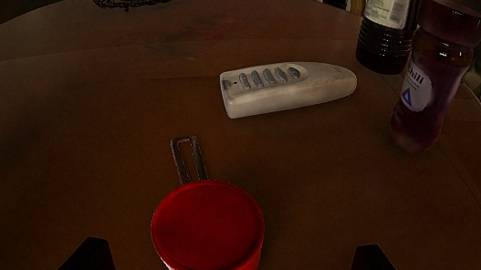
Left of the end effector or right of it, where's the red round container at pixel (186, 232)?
left
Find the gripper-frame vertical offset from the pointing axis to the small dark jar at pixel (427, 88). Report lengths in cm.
6 centimetres up
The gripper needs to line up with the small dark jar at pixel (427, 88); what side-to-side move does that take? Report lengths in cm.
13 centimetres to the right
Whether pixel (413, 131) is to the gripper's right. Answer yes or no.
yes
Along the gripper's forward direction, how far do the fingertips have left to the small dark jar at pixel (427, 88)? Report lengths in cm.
7 centimetres
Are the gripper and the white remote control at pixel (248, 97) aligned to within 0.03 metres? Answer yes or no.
no
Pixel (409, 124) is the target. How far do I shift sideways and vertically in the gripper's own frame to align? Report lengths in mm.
127 millimetres to the right; 28 millimetres up
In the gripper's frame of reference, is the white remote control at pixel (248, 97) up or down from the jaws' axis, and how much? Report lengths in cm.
5 centimetres up
